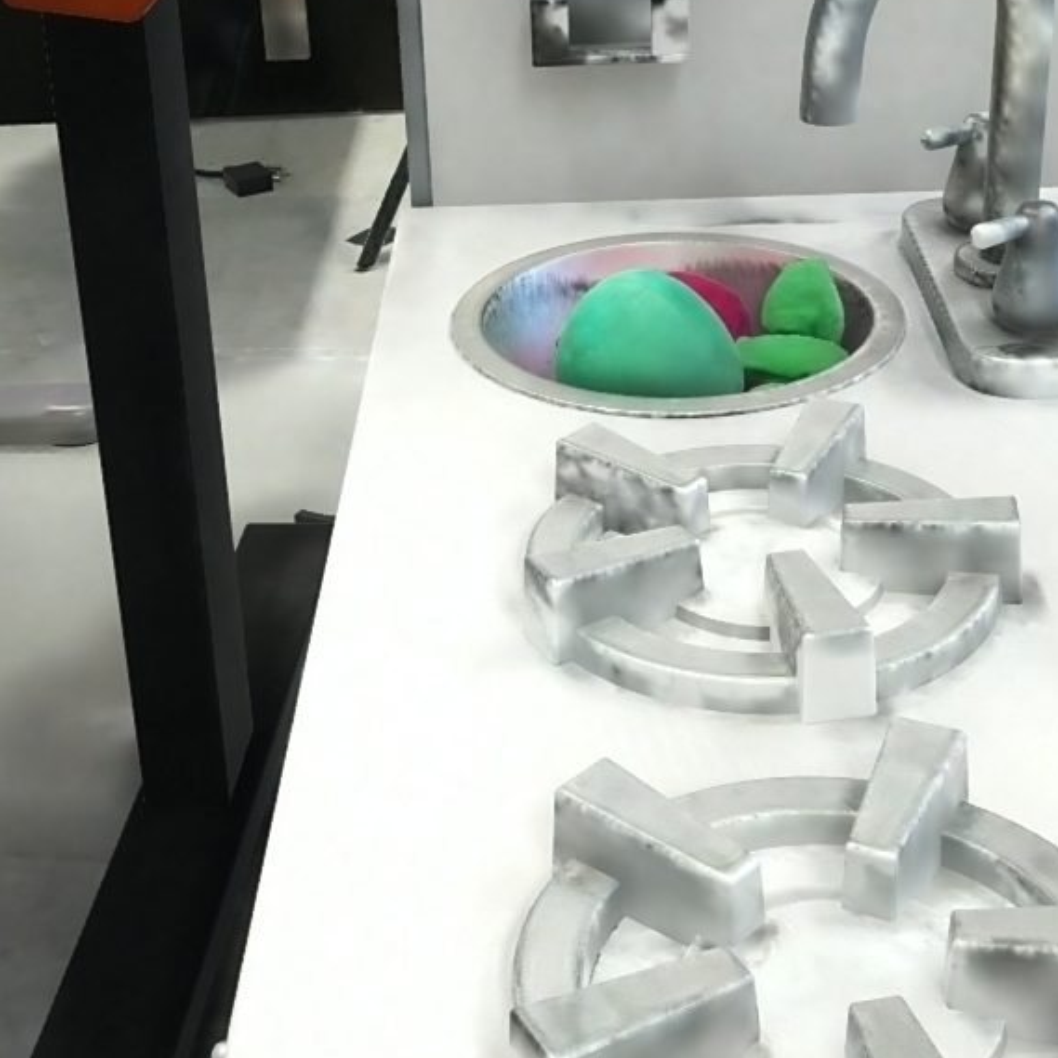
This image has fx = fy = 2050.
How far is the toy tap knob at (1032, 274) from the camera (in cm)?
71.7
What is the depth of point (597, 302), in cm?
70.6
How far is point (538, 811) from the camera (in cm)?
48.4
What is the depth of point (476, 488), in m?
0.635
